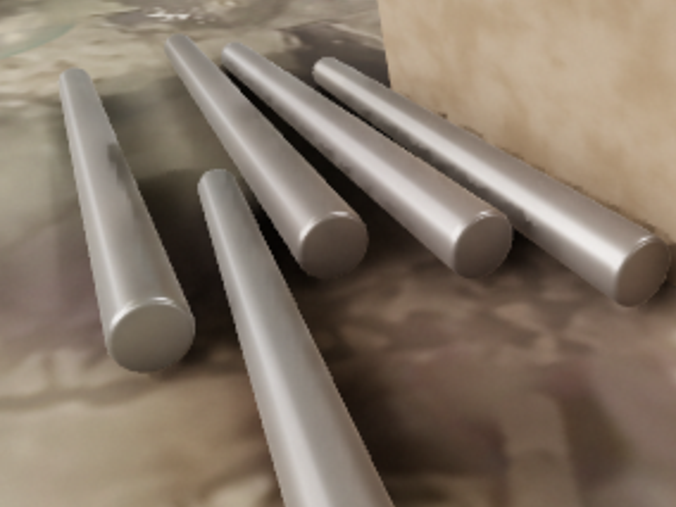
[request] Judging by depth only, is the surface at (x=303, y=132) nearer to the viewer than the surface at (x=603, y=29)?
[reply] no
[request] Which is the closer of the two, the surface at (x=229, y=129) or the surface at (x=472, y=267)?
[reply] the surface at (x=472, y=267)
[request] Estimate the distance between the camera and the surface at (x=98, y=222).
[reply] 25.1 centimetres
